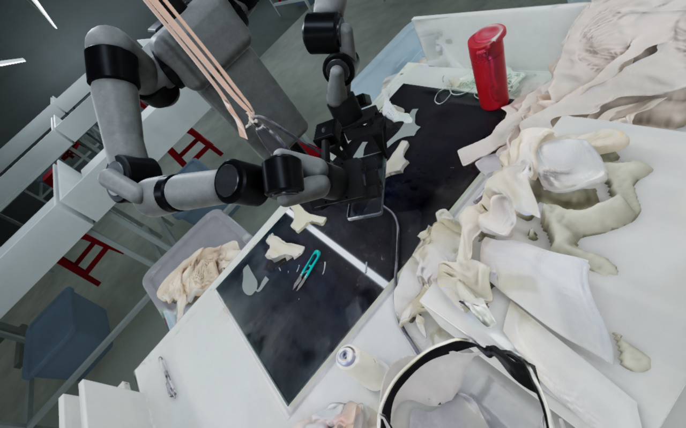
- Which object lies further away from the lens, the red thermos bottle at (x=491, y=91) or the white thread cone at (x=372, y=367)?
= red thermos bottle
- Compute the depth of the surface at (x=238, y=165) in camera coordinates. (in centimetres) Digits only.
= 47.2
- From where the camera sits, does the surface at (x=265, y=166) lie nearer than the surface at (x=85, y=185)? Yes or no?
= yes
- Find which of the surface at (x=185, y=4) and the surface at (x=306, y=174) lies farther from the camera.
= surface at (x=185, y=4)
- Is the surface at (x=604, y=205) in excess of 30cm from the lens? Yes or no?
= yes
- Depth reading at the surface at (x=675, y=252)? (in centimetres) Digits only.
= 38.5
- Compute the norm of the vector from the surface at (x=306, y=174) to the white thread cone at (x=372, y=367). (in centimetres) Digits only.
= 31.6
